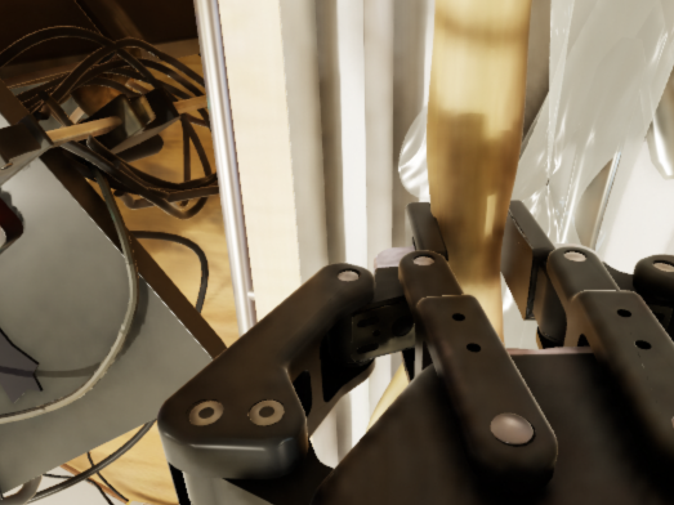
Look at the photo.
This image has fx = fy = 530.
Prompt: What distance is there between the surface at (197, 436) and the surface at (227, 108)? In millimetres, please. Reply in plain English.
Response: In the real scene, the surface at (197, 436) and the surface at (227, 108) are separated by 147 millimetres, point to point.

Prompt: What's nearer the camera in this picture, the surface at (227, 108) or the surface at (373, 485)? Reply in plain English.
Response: Of the surface at (227, 108) and the surface at (373, 485), the camera is closer to the surface at (373, 485).

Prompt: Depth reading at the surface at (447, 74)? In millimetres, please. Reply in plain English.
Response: In this image, the depth of the surface at (447, 74) is roughly 134 millimetres.

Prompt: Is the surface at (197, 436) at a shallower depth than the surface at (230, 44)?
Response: Yes.

